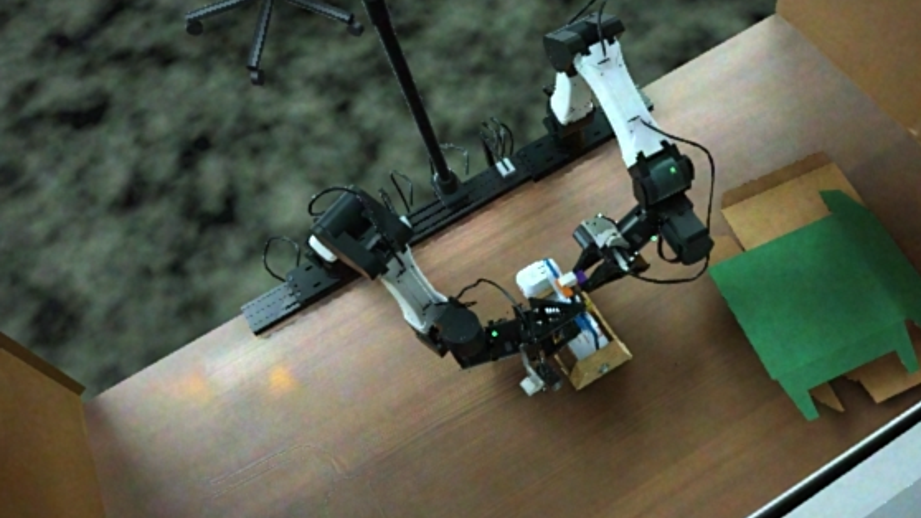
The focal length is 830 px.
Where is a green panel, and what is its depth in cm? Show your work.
Position in the image: (829, 259)
Opposite edges: (759, 178), (889, 397)
Span in the image = √((889 - 759)² + (397 - 178)²) = 255 px
Real span ≈ 44.8 cm
Depth = focal length · real span / span in the image = 830 · 44.8 / 255 = 145.8 cm
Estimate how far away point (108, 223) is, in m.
2.59
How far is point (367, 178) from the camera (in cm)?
256.6
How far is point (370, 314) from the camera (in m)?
1.53
